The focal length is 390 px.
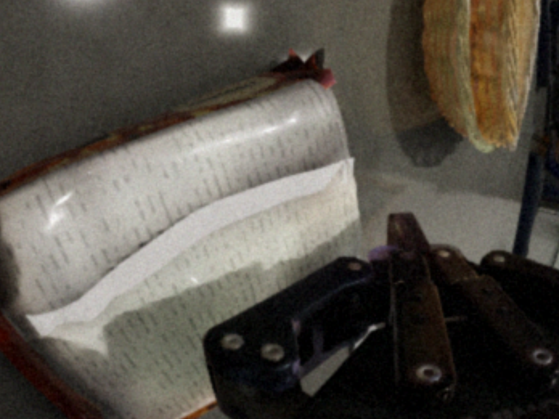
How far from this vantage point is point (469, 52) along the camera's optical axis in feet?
0.701

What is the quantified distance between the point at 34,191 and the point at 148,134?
0.040 meters

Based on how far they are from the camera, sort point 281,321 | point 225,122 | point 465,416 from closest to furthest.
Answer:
point 465,416, point 281,321, point 225,122

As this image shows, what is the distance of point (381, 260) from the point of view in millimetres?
131

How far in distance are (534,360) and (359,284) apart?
56 millimetres

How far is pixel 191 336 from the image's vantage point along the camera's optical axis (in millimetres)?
138

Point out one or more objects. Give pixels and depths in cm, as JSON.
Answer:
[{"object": "wicker basket", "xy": [511, 47], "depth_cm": 19.3}]

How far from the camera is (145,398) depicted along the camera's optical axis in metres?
0.133

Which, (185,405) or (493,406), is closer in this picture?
(493,406)

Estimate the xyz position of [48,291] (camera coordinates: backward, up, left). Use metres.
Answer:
(-0.101, -0.026, 0.069)

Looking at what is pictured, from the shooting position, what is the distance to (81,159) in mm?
104

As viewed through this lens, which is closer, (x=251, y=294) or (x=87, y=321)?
(x=87, y=321)

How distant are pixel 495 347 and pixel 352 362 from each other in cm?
3.3

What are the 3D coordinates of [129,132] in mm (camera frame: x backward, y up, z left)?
(-119, 24, 49)

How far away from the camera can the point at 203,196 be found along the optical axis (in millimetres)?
123

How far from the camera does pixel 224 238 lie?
0.134 metres

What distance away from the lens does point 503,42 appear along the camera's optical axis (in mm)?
195
